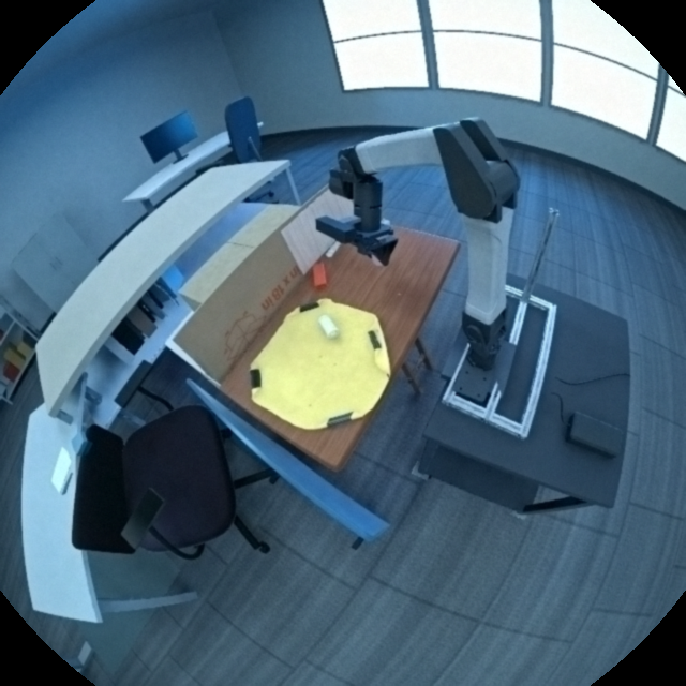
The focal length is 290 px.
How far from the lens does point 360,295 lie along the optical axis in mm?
692

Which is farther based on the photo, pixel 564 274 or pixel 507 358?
pixel 564 274

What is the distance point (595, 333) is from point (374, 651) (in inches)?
51.92

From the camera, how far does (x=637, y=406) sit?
0.912 meters

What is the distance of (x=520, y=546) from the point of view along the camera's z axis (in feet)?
2.580

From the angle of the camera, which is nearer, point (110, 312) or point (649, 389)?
point (110, 312)

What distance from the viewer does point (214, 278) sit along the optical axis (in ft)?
2.703

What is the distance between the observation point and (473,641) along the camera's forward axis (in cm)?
59.9

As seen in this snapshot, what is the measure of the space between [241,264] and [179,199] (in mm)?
1255

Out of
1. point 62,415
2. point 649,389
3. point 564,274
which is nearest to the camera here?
point 62,415

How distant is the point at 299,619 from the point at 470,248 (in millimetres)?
1347

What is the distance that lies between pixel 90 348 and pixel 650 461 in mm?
2465

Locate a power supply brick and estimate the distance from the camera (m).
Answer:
(582,431), 0.425 m

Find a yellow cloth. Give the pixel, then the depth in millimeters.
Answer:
[324, 394], 560 millimeters

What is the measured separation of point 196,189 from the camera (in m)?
1.399

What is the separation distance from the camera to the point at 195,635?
72.6 centimetres

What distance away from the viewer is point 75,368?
2.444 feet

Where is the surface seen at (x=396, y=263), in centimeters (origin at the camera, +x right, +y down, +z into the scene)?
(13.9, -20.9, 73.4)

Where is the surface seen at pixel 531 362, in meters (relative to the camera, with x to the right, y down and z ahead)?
(0.431, 0.045, 0.570)
